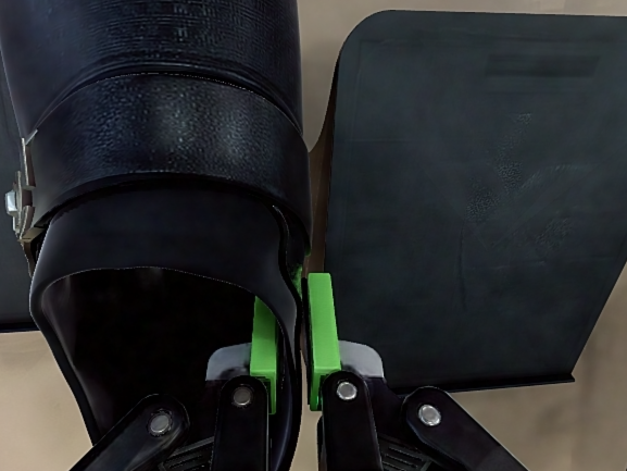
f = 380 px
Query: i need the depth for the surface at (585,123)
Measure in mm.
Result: 227
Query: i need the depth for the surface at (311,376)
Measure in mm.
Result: 103
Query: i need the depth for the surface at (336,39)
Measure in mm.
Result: 301
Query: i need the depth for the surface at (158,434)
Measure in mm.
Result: 81
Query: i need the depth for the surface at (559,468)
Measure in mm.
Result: 426
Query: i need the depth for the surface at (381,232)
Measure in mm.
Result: 234
